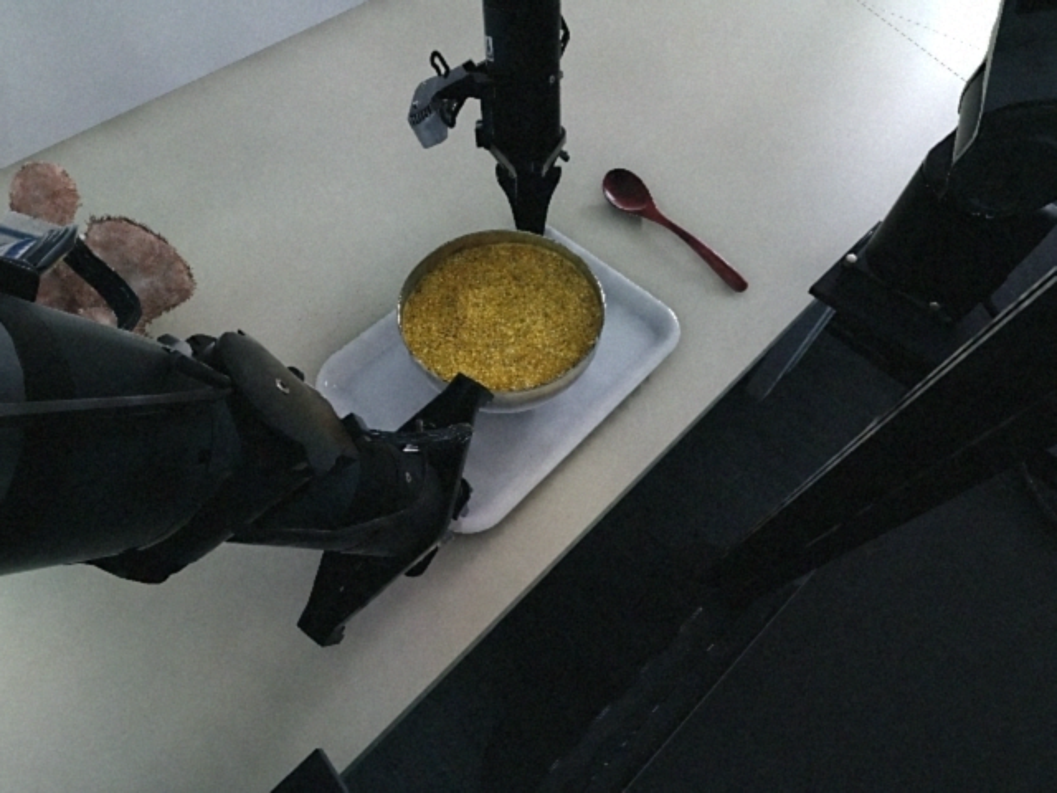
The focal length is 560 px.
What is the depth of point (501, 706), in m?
1.00
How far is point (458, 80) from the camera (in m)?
0.42
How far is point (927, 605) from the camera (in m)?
0.38
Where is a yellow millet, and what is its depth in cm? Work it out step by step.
Pixel: (494, 374)
Endpoints: (405, 318), (599, 318)
Apparent span = 599 - 405 = 194 px
Real span ≈ 14.3 cm
Depth = focal length × real span / apparent span = 560 × 14.3 / 194 = 41.3 cm
